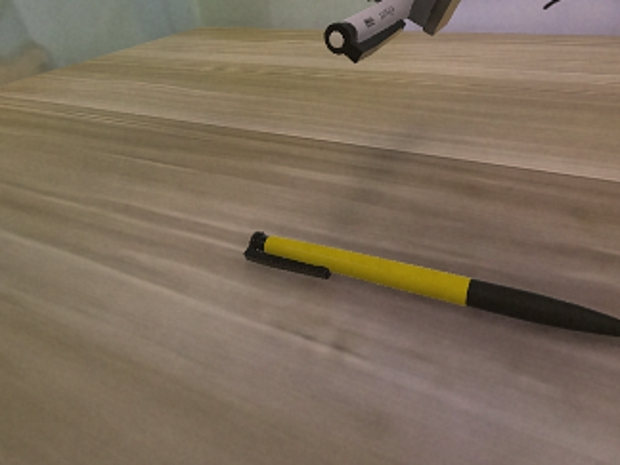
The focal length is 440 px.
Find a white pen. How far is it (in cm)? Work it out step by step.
Pixel: (383, 18)
Edges: (370, 8), (386, 43)
Span in the image = √((386 − 370)² + (43 − 8)²) = 38 px
Actual span ≈ 1.3 cm
Distance from the camera = focal length × actual span / span in the image = 440 × 1.3 / 38 = 15.1 cm
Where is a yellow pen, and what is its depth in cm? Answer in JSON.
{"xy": [297, 251], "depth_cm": 17.2}
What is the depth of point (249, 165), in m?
0.256
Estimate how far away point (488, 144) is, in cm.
25.6
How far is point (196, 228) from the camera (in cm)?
20.5
